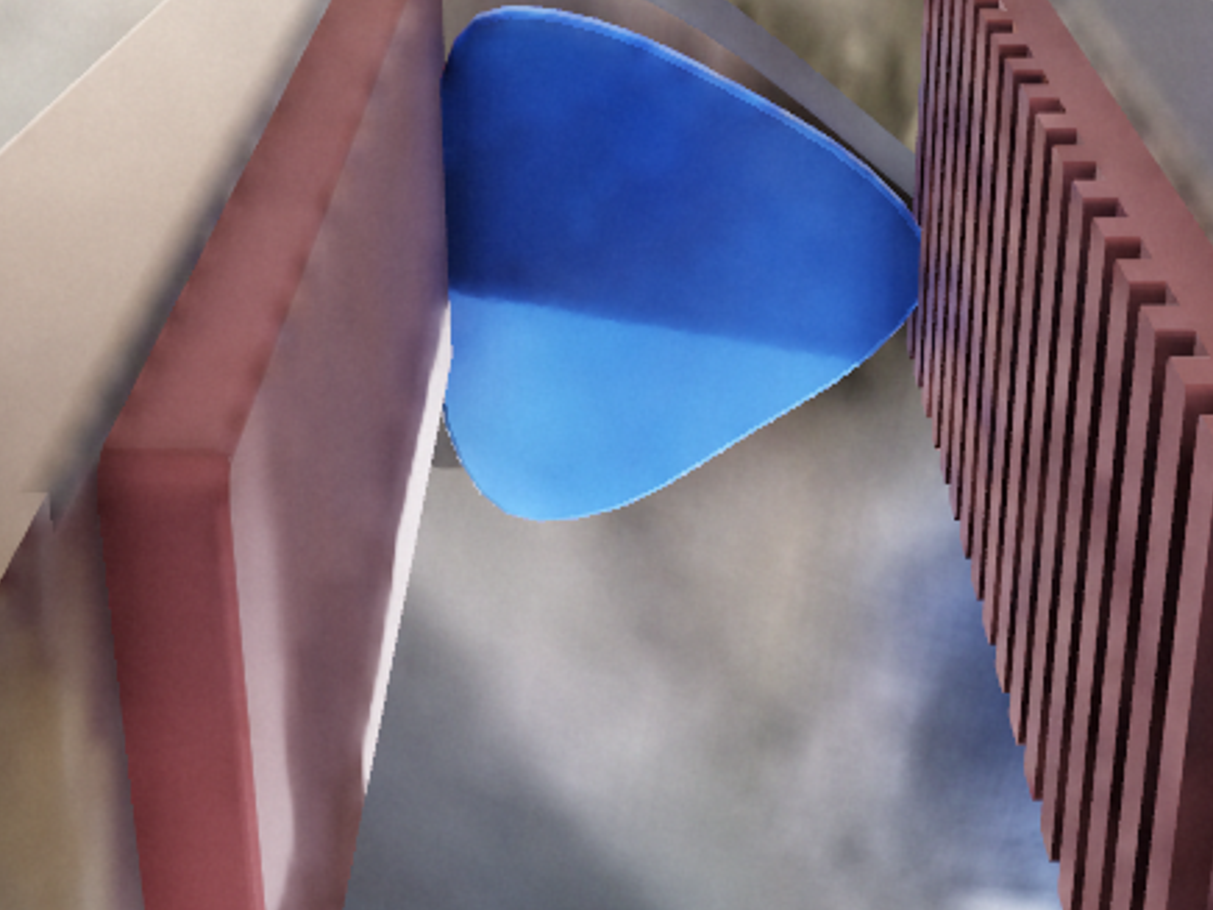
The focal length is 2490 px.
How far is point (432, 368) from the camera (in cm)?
11.4
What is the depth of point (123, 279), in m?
0.066
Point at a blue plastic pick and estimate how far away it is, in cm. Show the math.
Position in the image: (574, 212)
Edge pixels: (679, 53), (682, 475)
Size in the image = sqrt((682 - 679)^2 + (475 - 53)^2) = 422 px
True size: about 2.1 cm
Distance = focal length * true size / size in the image = 2490 * 2.1 / 422 = 12.4 cm
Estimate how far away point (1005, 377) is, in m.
0.093
